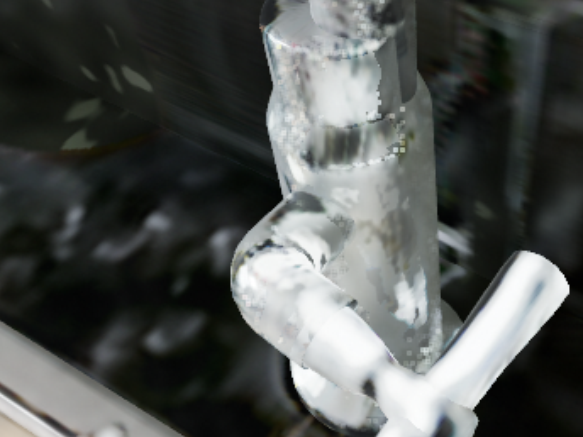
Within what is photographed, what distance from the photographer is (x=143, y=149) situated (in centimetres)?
26.3

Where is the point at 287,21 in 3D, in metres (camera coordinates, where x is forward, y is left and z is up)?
(0.125, 0.000, 0.029)

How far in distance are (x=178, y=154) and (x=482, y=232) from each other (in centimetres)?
10.2

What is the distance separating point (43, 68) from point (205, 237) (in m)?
0.10

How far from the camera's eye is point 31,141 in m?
0.27

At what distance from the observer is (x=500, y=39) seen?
158 millimetres

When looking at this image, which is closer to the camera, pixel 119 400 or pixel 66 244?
pixel 119 400

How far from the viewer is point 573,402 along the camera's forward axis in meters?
0.19

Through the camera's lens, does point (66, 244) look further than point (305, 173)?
Yes

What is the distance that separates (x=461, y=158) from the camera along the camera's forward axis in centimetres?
18.7

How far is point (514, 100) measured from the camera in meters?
0.17

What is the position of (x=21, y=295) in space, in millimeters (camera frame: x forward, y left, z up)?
(231, 73, -21)

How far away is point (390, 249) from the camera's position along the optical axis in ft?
0.49

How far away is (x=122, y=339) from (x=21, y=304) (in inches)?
1.30

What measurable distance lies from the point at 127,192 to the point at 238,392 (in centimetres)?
7.9

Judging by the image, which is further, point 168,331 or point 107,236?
point 107,236

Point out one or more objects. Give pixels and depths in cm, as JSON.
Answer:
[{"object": "silver tap handle", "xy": [453, 381], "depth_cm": 11.7}]

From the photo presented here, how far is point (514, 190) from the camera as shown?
0.18 m
